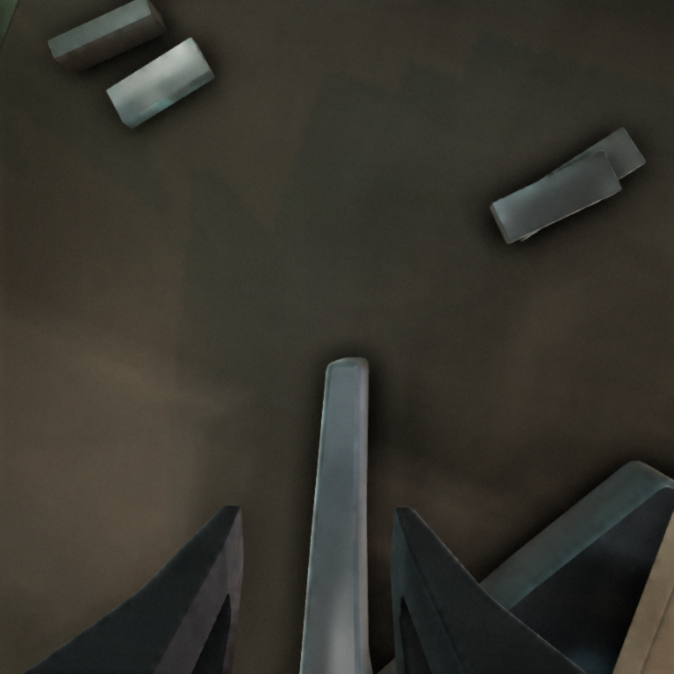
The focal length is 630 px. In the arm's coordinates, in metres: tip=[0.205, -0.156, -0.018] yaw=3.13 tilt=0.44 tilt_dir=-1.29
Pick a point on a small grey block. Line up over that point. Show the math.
Small grey block: at (586, 176)
Spot straight below the gripper: (329, 507)
Offset right in the image ~ 0.052 m
Offset up in the image ~ 0.070 m
Image right, in the arm's axes = (cos(yaw), sin(yaw)) = (cos(3.13), sin(3.13)) = (-1.000, 0.012)
Image up, in the arm's axes = (-sin(yaw), cos(yaw)) = (-0.012, -1.000)
Move = offset right * image right + offset up * image up = 0.052 * (-1.000, 0.012) + 0.070 * (-0.012, -1.000) = (-0.053, -0.069) m
Goal = tip + move = (0.205, -0.156) + (-0.053, -0.069) = (0.152, -0.225) m
Distance to move = sqrt((-0.053)**2 + (-0.069)**2) = 0.087 m
Lined up to begin with (within 0.02 m)? 0.087 >= 0.02, so no
